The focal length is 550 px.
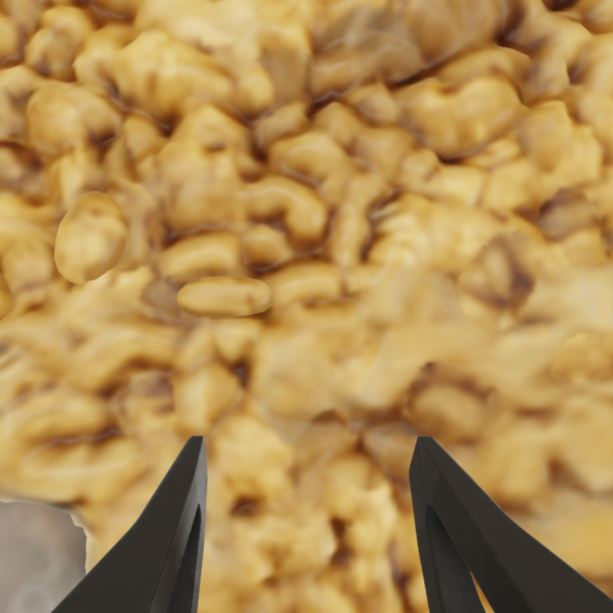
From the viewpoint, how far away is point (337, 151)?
0.215m

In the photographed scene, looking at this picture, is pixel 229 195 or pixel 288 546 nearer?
pixel 288 546

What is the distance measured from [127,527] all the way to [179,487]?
0.102 metres

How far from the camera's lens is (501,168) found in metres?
0.220

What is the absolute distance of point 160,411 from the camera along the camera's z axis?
198 mm

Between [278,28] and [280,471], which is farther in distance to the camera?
[278,28]

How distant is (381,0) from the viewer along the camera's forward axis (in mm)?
225

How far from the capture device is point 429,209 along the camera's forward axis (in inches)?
8.39

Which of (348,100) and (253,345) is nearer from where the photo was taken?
(253,345)

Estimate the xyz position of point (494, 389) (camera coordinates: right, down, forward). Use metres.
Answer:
(0.070, 0.032, 0.211)

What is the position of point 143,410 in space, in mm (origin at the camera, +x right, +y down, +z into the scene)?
(-60, 38, 198)

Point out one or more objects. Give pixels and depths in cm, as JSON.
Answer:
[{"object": "fried snack", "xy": [197, 299], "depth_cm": 19.8}]

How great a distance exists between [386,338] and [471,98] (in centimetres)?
9.6

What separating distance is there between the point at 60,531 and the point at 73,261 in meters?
0.098

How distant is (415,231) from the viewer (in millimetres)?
211

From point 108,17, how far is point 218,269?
115 mm

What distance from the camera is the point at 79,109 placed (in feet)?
0.697

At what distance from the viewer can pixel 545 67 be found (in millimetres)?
229
